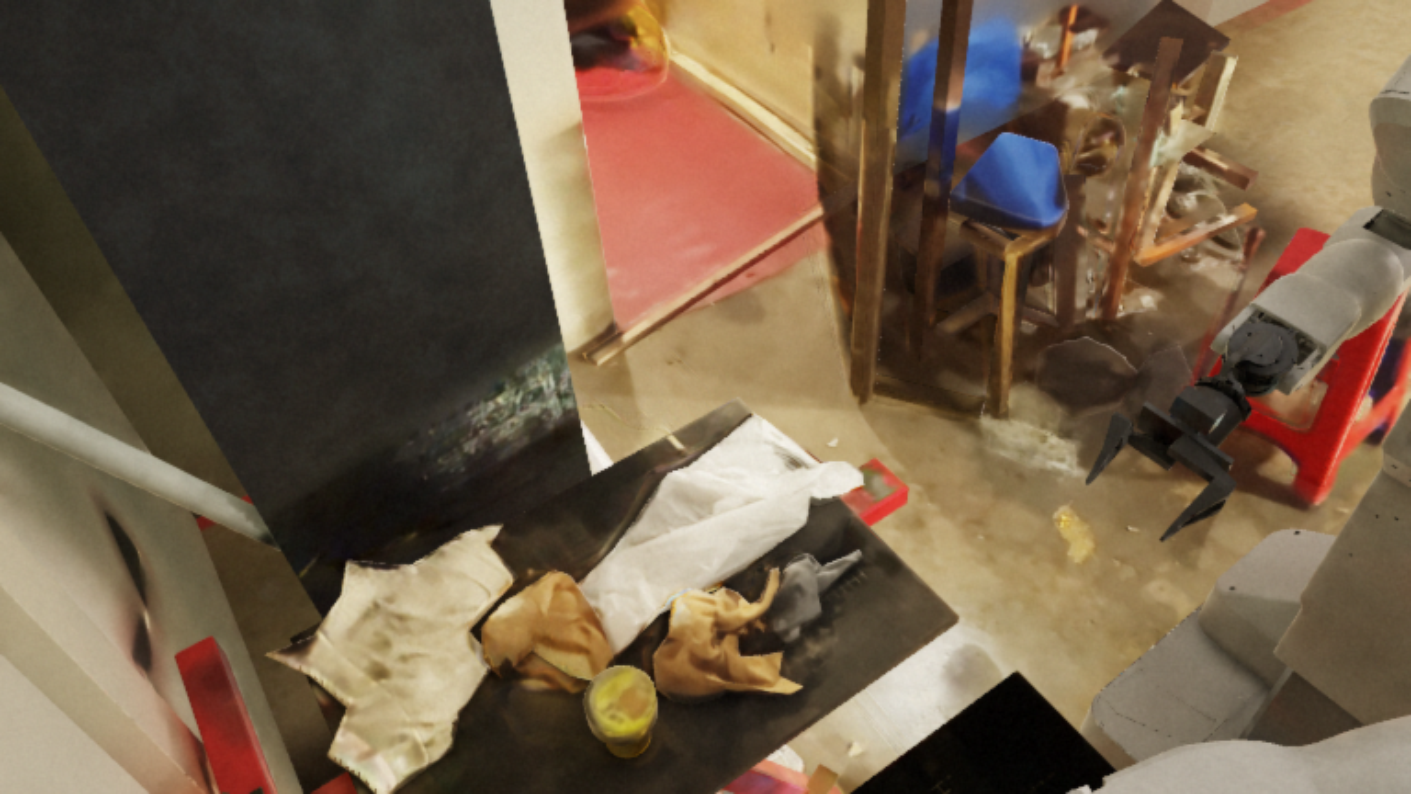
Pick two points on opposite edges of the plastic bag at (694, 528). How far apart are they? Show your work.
Actual size ≈ 31.2 cm
Edges: (589, 602), (808, 451)
Apparent size = √((808 − 589)² + (602 − 451)²) = 266 px
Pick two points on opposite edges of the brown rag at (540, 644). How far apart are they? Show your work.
Actual size ≈ 11.9 cm
Edges: (496, 673), (594, 610)
Apparent size = √((594 − 496)² + (673 − 610)²) = 117 px
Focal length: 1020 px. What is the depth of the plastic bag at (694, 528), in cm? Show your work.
Distance from the camera = focal length × actual size / apparent size = 1020 × 31.2 / 266 = 119.6 cm
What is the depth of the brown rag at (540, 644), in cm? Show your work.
Distance from the camera = focal length × actual size / apparent size = 1020 × 11.9 / 117 = 103.7 cm
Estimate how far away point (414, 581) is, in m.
1.132
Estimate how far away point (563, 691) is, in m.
1.044
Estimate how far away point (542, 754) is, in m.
0.999
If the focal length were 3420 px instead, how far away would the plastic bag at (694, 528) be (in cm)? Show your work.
Distance from the camera = focal length × actual size / apparent size = 3420 × 31.2 / 266 = 401.1 cm
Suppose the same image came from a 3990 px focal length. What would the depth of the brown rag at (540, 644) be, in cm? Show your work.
Distance from the camera = focal length × actual size / apparent size = 3990 × 11.9 / 117 = 405.8 cm
